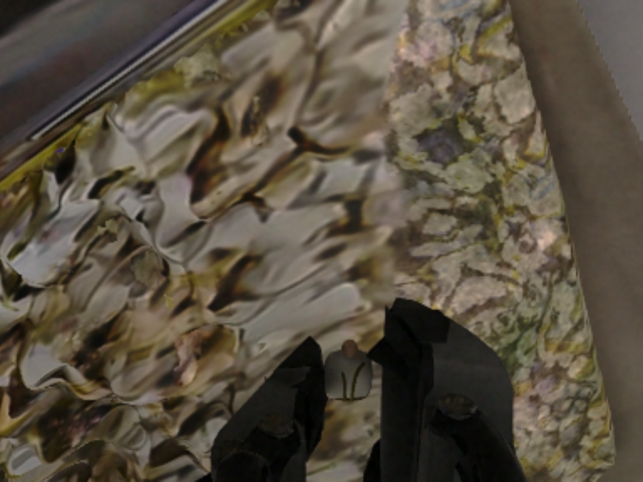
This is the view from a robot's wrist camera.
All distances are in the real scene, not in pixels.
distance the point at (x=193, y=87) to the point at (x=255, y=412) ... 87 mm
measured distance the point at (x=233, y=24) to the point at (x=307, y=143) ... 38 mm
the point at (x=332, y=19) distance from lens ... 173 mm
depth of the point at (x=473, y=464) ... 122 mm
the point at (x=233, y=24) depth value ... 180 mm
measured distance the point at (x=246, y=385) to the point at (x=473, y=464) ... 117 mm
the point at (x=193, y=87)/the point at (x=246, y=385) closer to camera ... The point at (x=193, y=87)
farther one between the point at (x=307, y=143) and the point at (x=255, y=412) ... The point at (x=307, y=143)
